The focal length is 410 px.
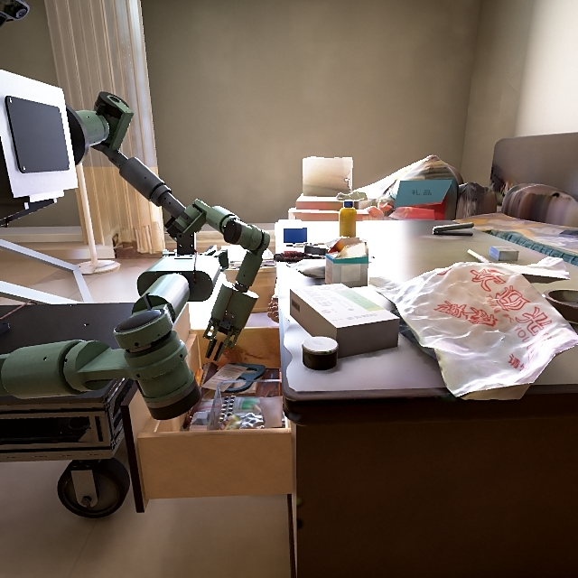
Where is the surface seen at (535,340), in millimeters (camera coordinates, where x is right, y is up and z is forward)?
(296, -61, 497)

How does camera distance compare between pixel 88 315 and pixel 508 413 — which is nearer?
pixel 508 413

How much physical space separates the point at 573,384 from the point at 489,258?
2.166 feet

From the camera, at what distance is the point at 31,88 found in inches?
32.91

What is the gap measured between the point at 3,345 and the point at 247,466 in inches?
26.75

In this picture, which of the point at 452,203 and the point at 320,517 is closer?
the point at 320,517

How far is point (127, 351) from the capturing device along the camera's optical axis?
408mm

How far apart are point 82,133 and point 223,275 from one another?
1838mm

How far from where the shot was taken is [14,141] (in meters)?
0.773

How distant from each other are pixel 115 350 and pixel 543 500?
0.596m

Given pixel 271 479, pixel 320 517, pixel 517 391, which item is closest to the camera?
pixel 517 391

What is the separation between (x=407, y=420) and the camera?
49.5cm

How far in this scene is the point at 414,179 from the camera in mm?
2402

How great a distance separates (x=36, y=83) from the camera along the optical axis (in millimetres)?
855

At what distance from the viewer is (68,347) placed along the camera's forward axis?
1.525 feet

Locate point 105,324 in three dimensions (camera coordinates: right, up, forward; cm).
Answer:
(-48.7, -9.4, 109.4)

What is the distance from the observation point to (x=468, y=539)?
582 millimetres
